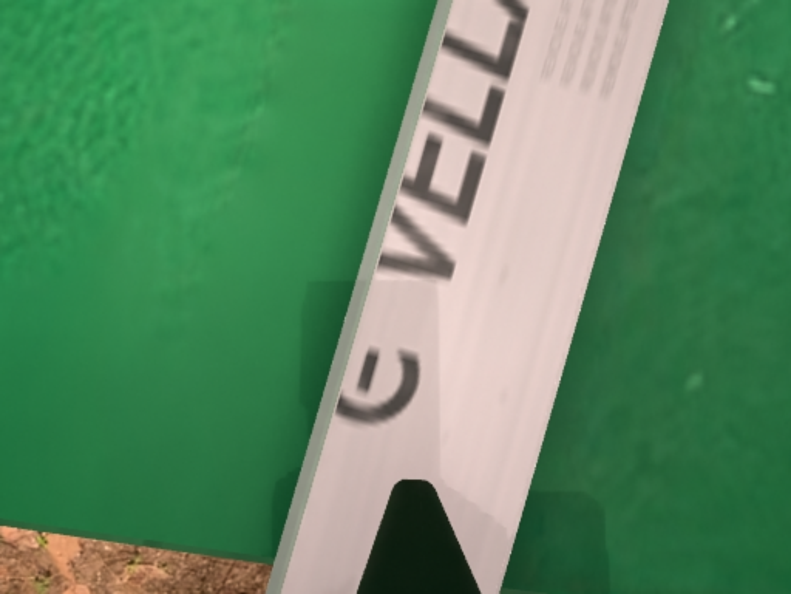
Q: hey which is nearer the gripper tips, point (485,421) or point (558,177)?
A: point (485,421)
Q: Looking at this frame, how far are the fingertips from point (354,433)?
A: roughly 3.0 cm
